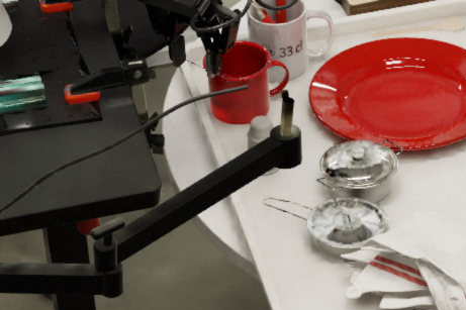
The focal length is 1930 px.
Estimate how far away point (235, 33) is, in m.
2.410
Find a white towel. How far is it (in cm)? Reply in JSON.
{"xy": [417, 235], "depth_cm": 226.9}
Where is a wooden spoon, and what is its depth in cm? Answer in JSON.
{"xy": [457, 23], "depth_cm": 273.8}
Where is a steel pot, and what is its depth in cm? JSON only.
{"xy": [374, 194], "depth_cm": 241.9}
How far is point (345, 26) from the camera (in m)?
2.721
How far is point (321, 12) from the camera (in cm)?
263.7
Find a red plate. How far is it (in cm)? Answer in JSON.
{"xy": [363, 83], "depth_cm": 263.6}
